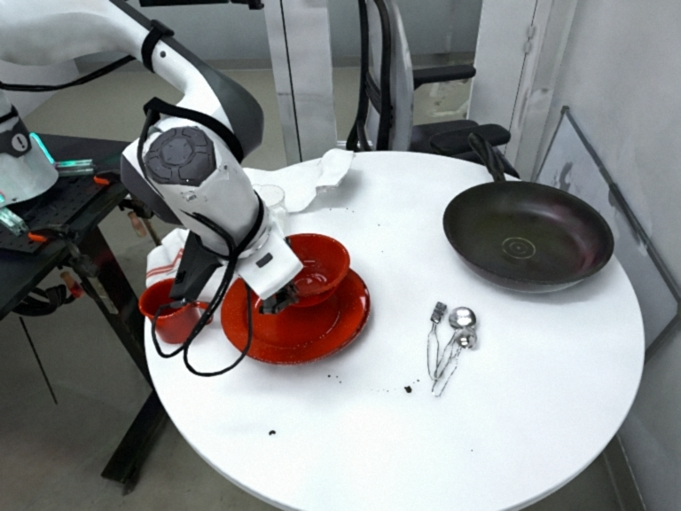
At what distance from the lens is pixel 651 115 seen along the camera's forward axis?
1.159m

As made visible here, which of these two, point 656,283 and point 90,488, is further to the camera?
point 90,488

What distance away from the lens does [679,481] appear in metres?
1.021

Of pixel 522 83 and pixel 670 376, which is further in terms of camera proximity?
pixel 522 83

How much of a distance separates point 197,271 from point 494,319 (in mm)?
513

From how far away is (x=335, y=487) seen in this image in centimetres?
61.6

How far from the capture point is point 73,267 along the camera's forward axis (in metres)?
0.952

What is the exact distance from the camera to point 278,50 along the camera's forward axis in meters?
1.821

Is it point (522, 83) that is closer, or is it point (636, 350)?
point (636, 350)

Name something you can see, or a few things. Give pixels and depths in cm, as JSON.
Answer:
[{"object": "small silver utensil", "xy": [462, 334], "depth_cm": 77.4}, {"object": "red plate", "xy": [368, 309], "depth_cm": 80.2}, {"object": "black frying pan", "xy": [497, 223], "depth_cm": 99.4}]

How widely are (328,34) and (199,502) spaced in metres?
1.657

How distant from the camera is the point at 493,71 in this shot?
1.806 m

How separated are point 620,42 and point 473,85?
597 millimetres

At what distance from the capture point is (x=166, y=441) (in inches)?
57.05

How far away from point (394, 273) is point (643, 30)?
3.198 feet

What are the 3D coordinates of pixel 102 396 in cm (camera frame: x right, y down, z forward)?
(-81.9, 48.3, 158.2)

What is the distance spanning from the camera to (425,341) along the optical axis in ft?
2.568

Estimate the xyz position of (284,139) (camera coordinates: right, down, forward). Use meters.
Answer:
(-0.256, -0.525, 2.088)
